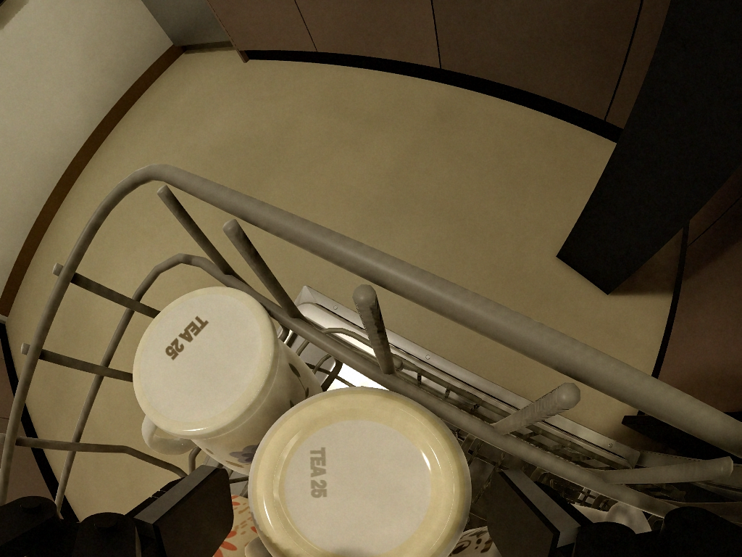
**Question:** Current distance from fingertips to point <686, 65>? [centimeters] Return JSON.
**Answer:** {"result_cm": 41.2}

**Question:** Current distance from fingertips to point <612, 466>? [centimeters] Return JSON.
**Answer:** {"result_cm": 31.3}

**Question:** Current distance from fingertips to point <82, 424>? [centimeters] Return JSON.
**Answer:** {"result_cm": 14.8}

